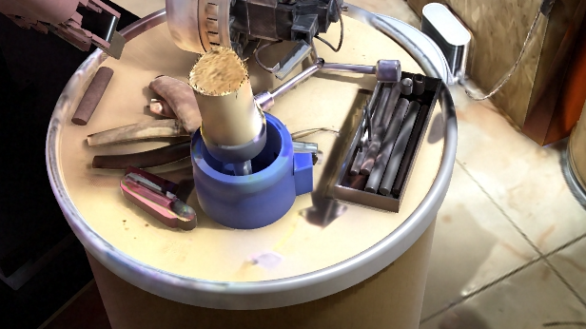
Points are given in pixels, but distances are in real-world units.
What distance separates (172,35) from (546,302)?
81.7 centimetres

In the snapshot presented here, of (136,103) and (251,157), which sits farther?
(136,103)

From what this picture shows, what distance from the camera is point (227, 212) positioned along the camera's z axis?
785mm

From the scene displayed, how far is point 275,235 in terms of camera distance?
0.796 meters

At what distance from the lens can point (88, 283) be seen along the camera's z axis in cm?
127.9

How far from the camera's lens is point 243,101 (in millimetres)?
726

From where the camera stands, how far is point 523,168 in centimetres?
159.5

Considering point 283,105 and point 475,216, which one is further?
point 475,216

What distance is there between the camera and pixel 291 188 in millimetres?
800

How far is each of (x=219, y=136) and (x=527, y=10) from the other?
893 mm

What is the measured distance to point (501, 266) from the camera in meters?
1.461

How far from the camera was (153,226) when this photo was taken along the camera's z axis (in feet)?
2.644

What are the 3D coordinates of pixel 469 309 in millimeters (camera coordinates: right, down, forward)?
(277, 228, 1410)

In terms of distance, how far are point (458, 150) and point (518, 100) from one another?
0.143 m

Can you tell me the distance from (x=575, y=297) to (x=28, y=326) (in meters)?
0.829

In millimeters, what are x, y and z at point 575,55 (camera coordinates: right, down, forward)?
(474, -183, 1506)

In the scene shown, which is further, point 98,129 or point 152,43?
point 152,43
